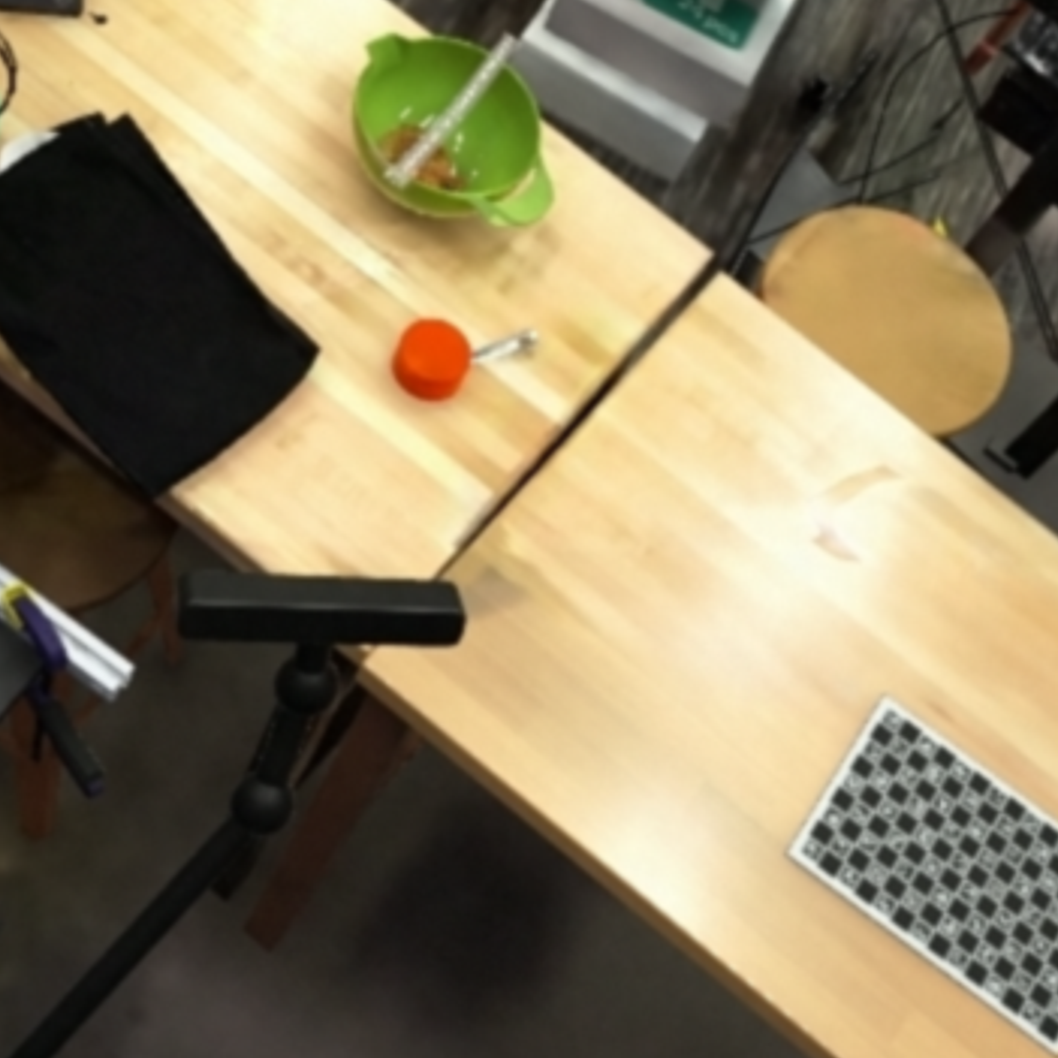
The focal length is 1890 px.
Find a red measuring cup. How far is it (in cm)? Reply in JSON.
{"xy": [417, 369], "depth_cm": 177.5}
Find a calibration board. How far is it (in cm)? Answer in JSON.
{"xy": [963, 848], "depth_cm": 174.4}
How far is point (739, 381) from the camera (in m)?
1.910
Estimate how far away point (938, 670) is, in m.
1.824
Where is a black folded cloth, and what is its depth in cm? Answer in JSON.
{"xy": [191, 339], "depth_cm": 174.3}
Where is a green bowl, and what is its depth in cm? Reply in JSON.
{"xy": [498, 152], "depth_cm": 192.2}
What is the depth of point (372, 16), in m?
1.986
